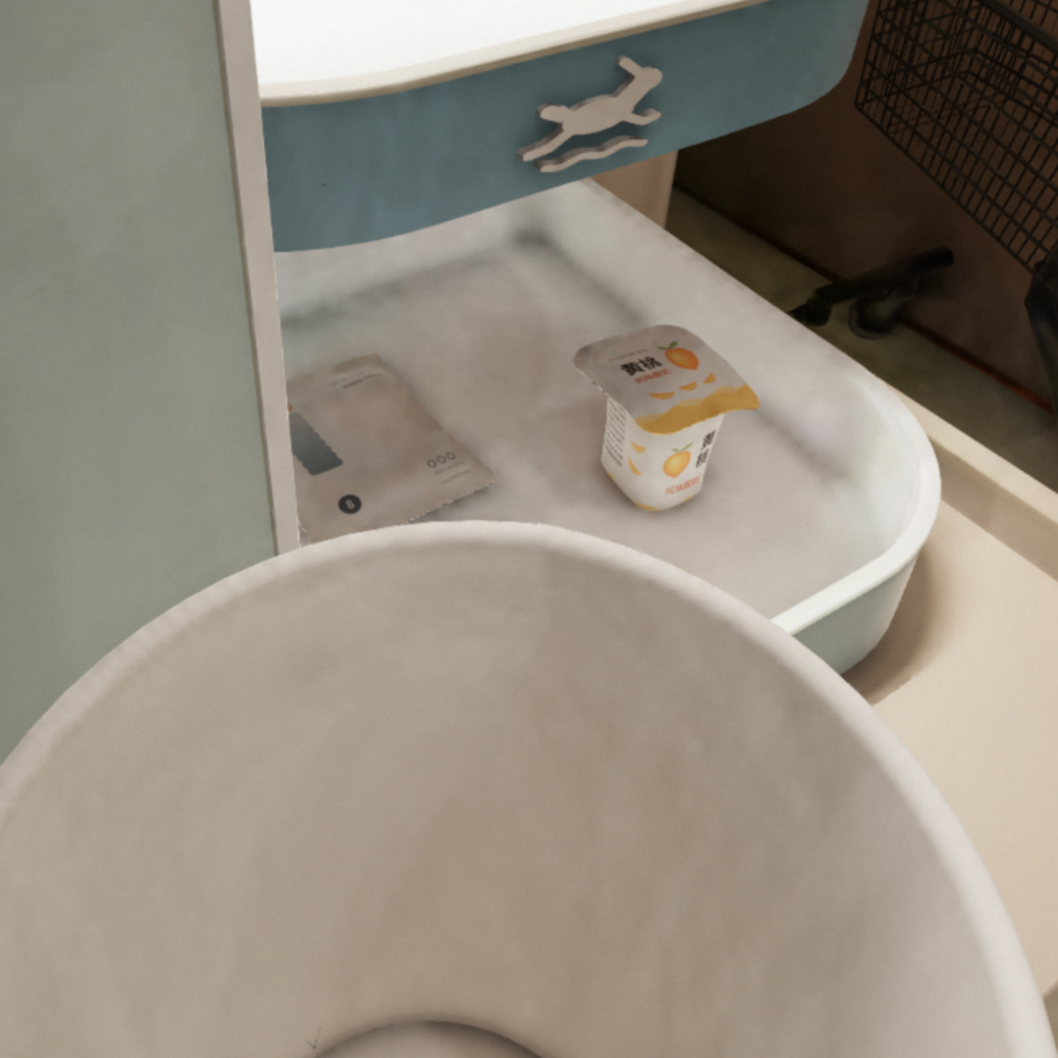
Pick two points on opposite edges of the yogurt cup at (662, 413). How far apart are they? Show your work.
Real span ≈ 7.5 cm
Opposite edges: (592, 343), (707, 459)
Span in the image = √((707 - 592)² + (459 - 343)²) = 163 px
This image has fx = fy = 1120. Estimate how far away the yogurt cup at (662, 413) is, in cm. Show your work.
Depth = focal length · real span / span in the image = 1120 · 7.5 / 163 = 51.5 cm
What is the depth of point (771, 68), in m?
0.353
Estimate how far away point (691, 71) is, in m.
0.334
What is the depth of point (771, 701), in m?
0.089
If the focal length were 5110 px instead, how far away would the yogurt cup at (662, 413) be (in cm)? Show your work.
Depth = focal length · real span / span in the image = 5110 · 7.5 / 163 = 235.1 cm
